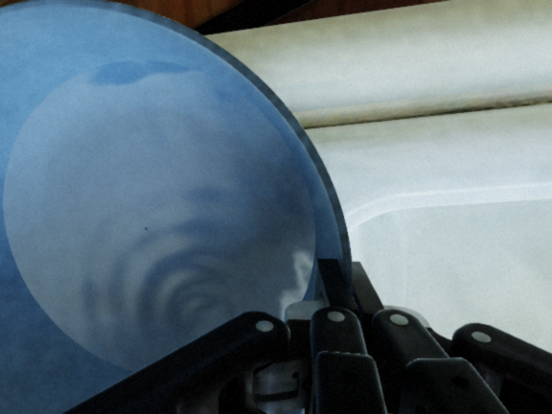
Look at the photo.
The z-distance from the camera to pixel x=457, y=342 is 11.9 cm.
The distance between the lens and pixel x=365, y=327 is 13.2 cm.
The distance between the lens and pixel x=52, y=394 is 20.8 cm.
